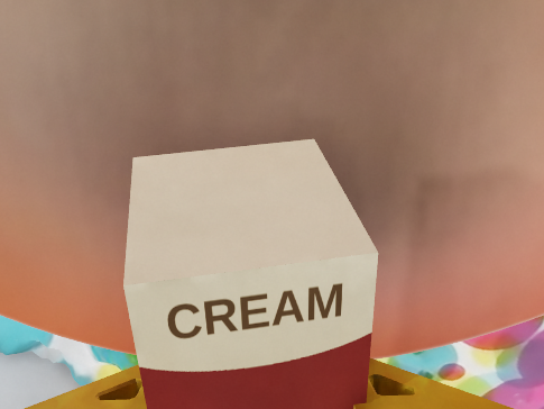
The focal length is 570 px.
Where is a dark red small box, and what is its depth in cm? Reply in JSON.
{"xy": [232, 329], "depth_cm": 6.3}
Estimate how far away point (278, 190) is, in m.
0.073
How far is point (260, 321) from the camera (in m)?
0.063
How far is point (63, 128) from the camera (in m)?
0.130
